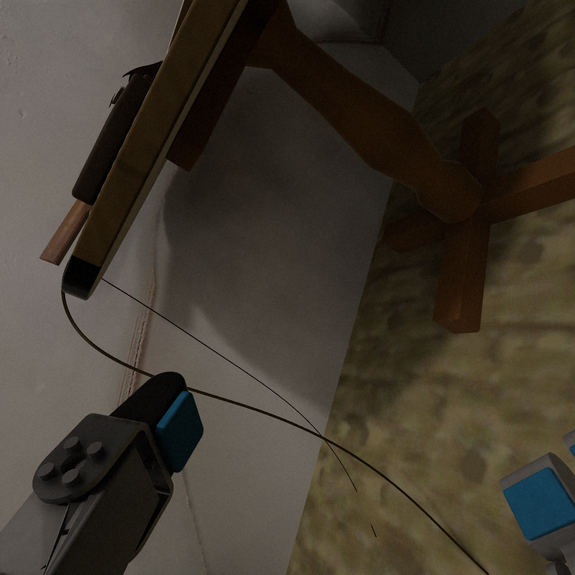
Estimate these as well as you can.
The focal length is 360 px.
Prompt: Along the viewing direction, how far away is the spot at pixel 432,534?
Response: The range from the camera to the spot at pixel 432,534 is 0.707 m.

Prompt: distance from the long wooden strip at 50,252 to the spot at pixel 296,535?
Response: Going straight from the long wooden strip at 50,252 to the spot at pixel 296,535 covers 0.954 m.

Prompt: For this image, is the long wooden strip at 50,252 less than 0.5 m away from the camera? Reply YES or NO.
Response: NO

Prompt: Of the spot at pixel 443,454 and the spot at pixel 526,2, which is a longer way from the camera?
Response: Depth comparison of the spot at pixel 443,454 and the spot at pixel 526,2: the farther is the spot at pixel 526,2.

Prompt: I'd like to know which is nearer the camera: the spot at pixel 546,283 or the spot at pixel 296,535.
Response: For the spot at pixel 546,283 versus the spot at pixel 296,535, closer to the camera is the spot at pixel 546,283.

Prompt: Which is the more faraway one, the spot at pixel 509,297 or the spot at pixel 323,444?
Response: Given the spot at pixel 509,297 and the spot at pixel 323,444, the farther one from the lens is the spot at pixel 323,444.

